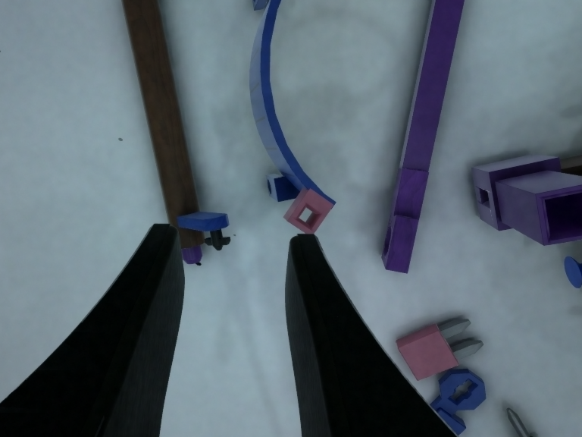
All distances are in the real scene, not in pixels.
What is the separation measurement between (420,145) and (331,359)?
0.727 ft

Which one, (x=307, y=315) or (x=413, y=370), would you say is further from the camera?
(x=413, y=370)

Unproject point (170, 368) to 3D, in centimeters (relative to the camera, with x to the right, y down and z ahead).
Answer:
(-2.8, 3.5, 9.2)

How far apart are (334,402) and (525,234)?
194 millimetres

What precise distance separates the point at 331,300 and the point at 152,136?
0.25 metres

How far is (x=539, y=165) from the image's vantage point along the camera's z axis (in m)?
0.24

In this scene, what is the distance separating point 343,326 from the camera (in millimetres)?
73

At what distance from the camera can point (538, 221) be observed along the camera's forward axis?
0.649 ft

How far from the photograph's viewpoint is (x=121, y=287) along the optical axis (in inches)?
2.93

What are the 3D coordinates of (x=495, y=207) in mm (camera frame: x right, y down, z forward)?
(120, -7, 250)

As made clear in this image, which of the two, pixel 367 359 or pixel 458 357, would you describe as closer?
pixel 367 359

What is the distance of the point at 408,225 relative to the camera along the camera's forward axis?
0.26 m

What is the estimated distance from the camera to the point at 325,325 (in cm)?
7.3

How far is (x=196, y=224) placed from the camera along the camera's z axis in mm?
265

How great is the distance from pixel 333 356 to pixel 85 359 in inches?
1.57

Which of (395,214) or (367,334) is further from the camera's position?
(395,214)

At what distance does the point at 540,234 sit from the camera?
199 millimetres
